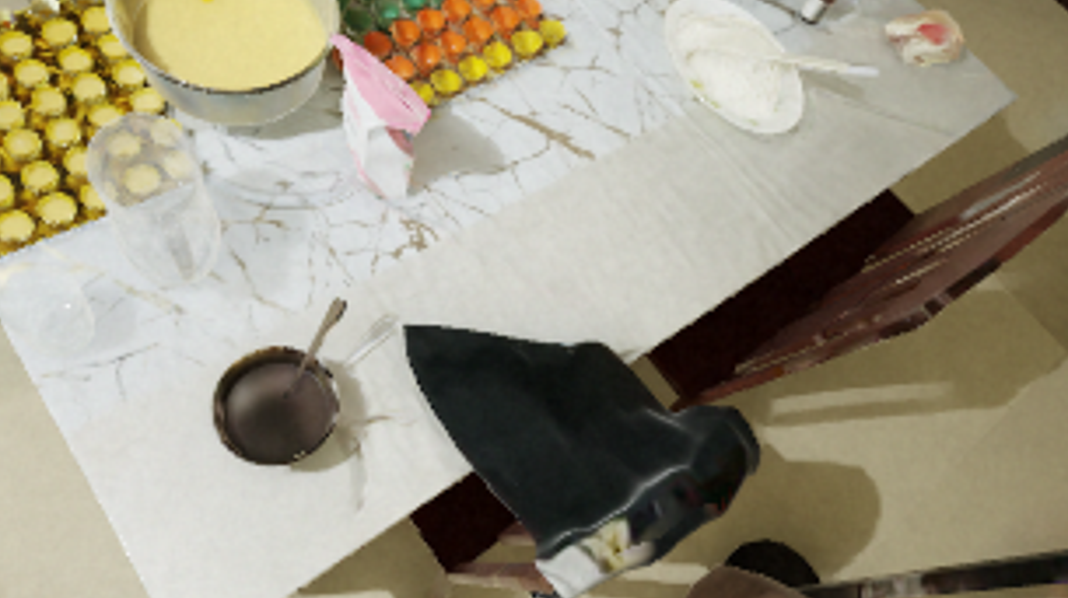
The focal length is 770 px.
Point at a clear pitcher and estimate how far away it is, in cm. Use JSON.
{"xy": [127, 148], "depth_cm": 85.9}
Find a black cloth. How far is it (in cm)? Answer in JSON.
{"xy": [562, 410], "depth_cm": 97.9}
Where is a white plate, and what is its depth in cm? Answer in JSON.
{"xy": [702, 5], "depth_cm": 134.4}
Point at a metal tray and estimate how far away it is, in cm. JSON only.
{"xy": [12, 176], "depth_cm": 96.0}
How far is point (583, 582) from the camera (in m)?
0.80
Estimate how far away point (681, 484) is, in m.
0.81
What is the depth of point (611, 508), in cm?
86.0
